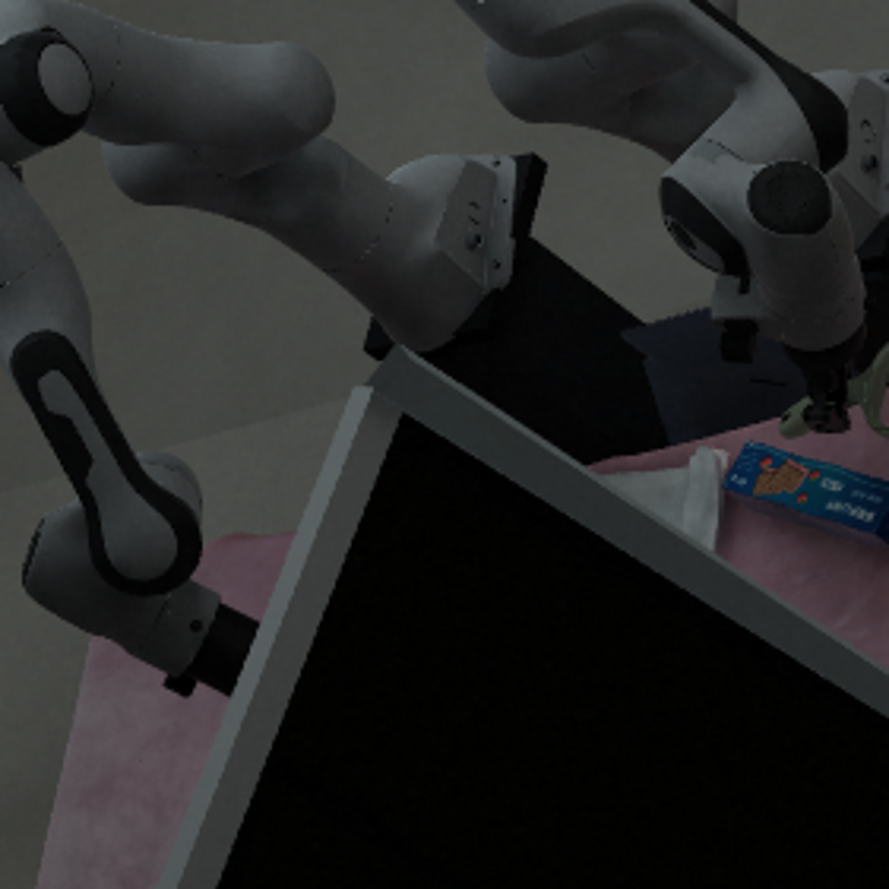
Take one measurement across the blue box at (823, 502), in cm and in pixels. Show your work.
Actual size ~ 6.2 cm
Opposite edges: (816, 529), (835, 465)
Size in the image = sqrt((835 - 816)**2 + (529 - 465)**2) = 67 px
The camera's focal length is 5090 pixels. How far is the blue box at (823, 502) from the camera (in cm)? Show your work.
Distance from the camera = focal length * actual size / size in the image = 5090 * 6.2 / 67 = 471.0 cm
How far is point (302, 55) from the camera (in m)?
4.83
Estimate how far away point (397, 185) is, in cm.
503.1
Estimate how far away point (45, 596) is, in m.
4.66
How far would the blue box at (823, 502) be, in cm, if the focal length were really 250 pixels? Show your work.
Distance from the camera = focal length * actual size / size in the image = 250 * 6.2 / 67 = 23.1 cm
